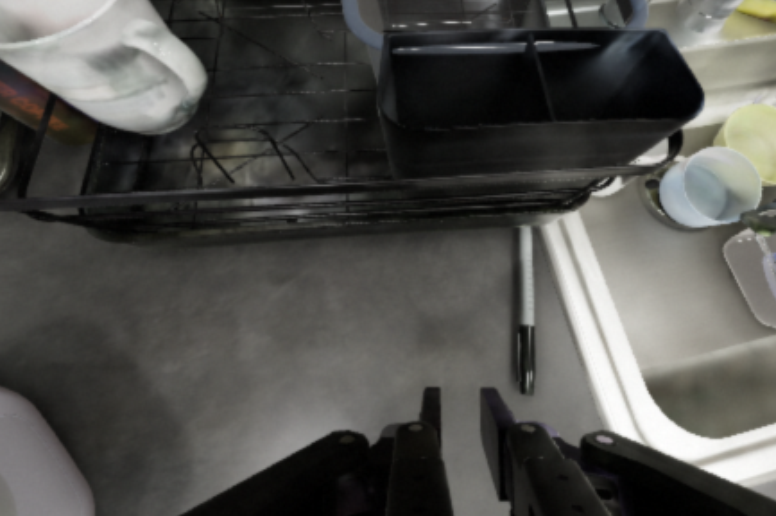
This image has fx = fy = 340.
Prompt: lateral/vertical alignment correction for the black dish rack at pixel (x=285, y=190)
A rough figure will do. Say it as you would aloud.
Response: Eight centimetres to the left, ten centimetres up.

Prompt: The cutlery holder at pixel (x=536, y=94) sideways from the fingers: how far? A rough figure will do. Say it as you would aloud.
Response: Four centimetres to the right.

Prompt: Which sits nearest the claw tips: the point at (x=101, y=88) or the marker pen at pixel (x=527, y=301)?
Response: The marker pen.

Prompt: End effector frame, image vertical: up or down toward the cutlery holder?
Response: Up.

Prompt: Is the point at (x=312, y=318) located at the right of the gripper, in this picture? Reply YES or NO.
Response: NO.

